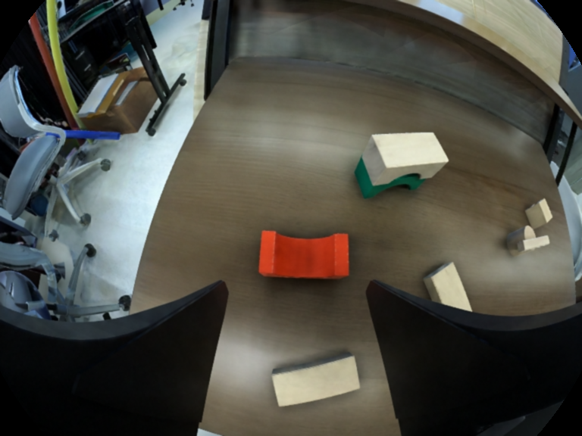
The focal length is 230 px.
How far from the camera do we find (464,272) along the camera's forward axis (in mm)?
169

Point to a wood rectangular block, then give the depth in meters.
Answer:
[330,381], 0.128 meters

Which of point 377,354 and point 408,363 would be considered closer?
point 408,363

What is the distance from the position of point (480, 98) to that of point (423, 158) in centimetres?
30.0

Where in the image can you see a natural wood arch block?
[408,147]

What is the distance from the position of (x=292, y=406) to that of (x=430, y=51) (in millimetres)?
468

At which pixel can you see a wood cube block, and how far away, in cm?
(542, 213), 16.0 cm

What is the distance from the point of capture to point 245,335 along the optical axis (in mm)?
155

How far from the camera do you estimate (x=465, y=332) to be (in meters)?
0.04

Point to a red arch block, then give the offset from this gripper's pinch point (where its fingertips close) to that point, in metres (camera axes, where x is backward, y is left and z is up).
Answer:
(304, 253), offset (-0.056, -0.006, 0.009)

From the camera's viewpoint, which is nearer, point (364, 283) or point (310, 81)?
point (364, 283)

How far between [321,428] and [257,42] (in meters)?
0.47

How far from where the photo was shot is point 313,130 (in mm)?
224

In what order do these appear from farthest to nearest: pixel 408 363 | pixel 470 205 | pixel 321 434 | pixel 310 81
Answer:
1. pixel 310 81
2. pixel 470 205
3. pixel 321 434
4. pixel 408 363

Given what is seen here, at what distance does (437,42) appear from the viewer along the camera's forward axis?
224 mm

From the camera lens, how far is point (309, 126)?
22.6 centimetres

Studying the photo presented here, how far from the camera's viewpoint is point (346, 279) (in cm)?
17.0

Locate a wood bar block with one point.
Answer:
[539,241]

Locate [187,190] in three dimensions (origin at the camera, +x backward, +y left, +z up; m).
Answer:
(-0.199, 0.098, 0.026)

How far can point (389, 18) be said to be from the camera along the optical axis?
8.73 inches

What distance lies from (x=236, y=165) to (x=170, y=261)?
0.11 m

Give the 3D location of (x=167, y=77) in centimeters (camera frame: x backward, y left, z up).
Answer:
(-135.4, 97.3, 110.4)
